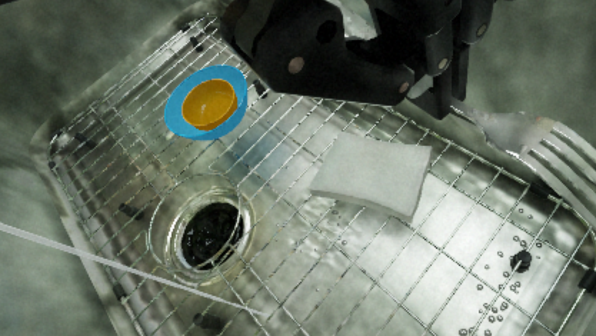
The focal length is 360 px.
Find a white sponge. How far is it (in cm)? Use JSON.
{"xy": [363, 168], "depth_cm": 36.3}
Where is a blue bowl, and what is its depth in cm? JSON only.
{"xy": [200, 76], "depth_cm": 49.5}
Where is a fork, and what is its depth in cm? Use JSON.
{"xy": [532, 132], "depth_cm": 13.0}
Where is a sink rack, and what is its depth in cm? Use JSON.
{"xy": [583, 285], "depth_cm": 27.7}
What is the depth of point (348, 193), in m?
0.354
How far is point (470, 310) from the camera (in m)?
0.314
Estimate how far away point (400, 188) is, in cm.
34.0
